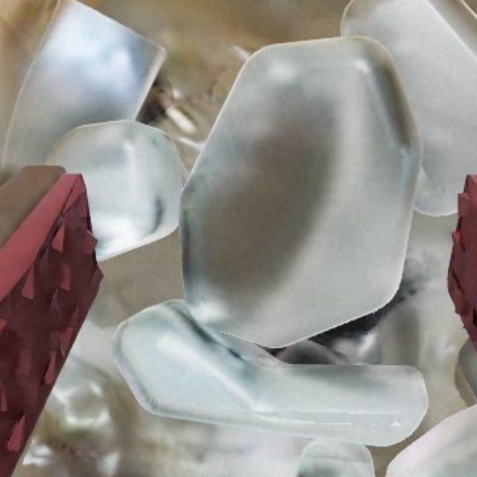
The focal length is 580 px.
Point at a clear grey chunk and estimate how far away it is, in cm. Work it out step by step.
Pixel: (323, 224)
Opposite edges: (271, 348), (325, 38)
Span in pixels = sqrt((325 - 271)^2 + (348 - 38)^2) = 315 px
Real span: about 4.2 cm
Depth = focal length * real span / span in pixels = 580 * 4.2 / 315 = 7.7 cm
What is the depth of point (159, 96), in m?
0.133
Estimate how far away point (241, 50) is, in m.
0.121
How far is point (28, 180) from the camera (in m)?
0.067
